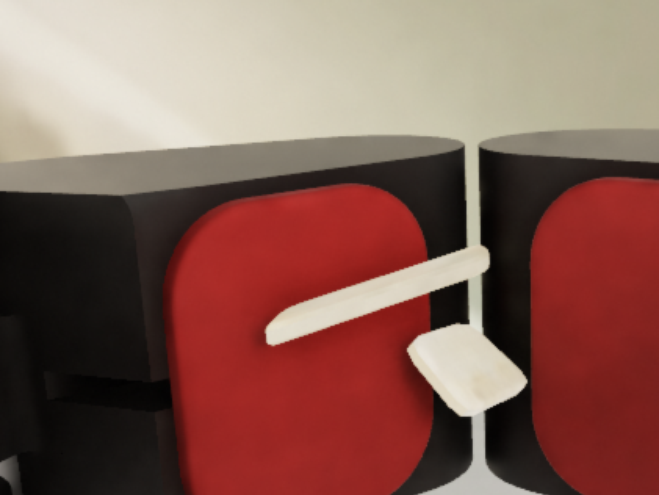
With the pale beige stick at x=335, y=314 set to zero depth, the spot at x=188, y=11 sits at nineteen centimetres.
From the pale beige stick at x=335, y=314 to the spot at x=392, y=28 it is twenty centimetres.
The distance between the lens and the spot at x=25, y=36 is thirty centimetres.
Looking through the camera, the spot at x=19, y=93 is about thirty-one centimetres away.
The distance between the camera and the spot at x=573, y=163 comes out to twelve centimetres.
The z-distance from the camera to the spot at x=514, y=27 is thirty-one centimetres.
The scene depth at the spot at x=392, y=28 is thirty-one centimetres.
